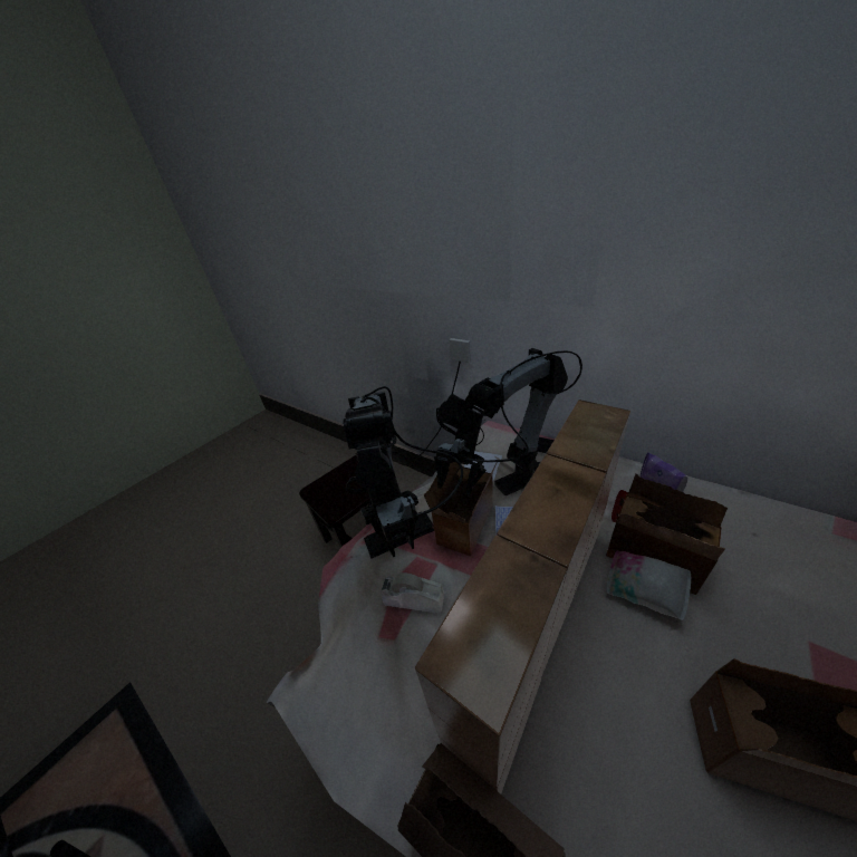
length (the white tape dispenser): 15.5 centimetres
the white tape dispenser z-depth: 89.7 centimetres
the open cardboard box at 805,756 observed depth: 60.0 centimetres
